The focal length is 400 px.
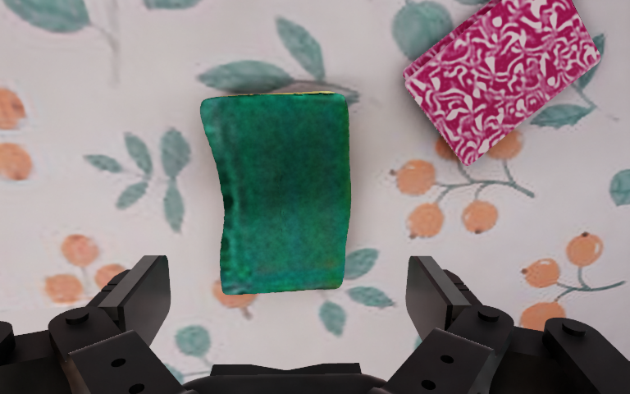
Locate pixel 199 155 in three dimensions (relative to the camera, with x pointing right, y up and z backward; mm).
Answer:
(-62, 22, -217)

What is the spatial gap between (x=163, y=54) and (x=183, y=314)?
5.78 inches

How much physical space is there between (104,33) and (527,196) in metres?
0.242

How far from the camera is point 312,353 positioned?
0.828ft

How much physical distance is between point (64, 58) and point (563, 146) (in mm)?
268

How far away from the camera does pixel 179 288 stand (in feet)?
0.777

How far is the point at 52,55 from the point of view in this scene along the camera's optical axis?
0.201 meters

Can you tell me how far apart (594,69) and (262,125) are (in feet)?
0.587

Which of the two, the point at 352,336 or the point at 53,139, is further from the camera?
the point at 352,336

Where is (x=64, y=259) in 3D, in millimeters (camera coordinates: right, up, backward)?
(-142, -36, -229)

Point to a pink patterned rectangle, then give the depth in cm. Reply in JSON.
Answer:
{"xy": [528, 44], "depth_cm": 20.4}

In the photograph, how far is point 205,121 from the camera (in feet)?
0.596

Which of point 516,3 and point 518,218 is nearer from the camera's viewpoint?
point 516,3

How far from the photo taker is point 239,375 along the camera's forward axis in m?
0.081

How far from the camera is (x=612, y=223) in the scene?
239mm

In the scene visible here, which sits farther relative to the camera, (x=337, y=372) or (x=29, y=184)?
(x=29, y=184)

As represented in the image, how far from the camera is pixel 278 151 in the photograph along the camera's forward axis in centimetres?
18.7

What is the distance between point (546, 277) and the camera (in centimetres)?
24.6
